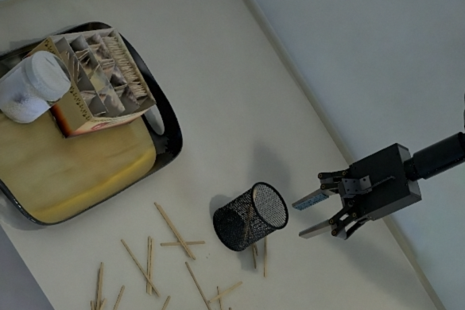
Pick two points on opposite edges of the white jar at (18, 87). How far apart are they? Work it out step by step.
Physical size: about 8.1 cm
Opposite edges: (6, 73), (41, 114)
Apparent size = sqrt((41 - 6)^2 + (114 - 73)^2) = 54 px
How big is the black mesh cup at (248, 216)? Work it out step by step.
Physical size: about 13.0 cm
Opposite edges: (217, 234), (282, 198)
Apparent size = sqrt((282 - 217)^2 + (234 - 198)^2) = 74 px
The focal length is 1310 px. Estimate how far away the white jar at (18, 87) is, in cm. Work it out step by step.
Distance from the camera = focal length * physical size / apparent size = 1310 * 8.1 / 54 = 196.5 cm
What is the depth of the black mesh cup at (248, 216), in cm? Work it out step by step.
Distance from the camera = focal length * physical size / apparent size = 1310 * 13.0 / 74 = 230.1 cm
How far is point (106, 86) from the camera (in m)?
2.085
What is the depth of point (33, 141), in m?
2.006
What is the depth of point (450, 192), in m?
2.600
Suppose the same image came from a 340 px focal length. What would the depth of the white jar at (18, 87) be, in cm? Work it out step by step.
Distance from the camera = focal length * physical size / apparent size = 340 * 8.1 / 54 = 51.0 cm
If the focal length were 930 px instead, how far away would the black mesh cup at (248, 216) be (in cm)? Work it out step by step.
Distance from the camera = focal length * physical size / apparent size = 930 * 13.0 / 74 = 163.4 cm
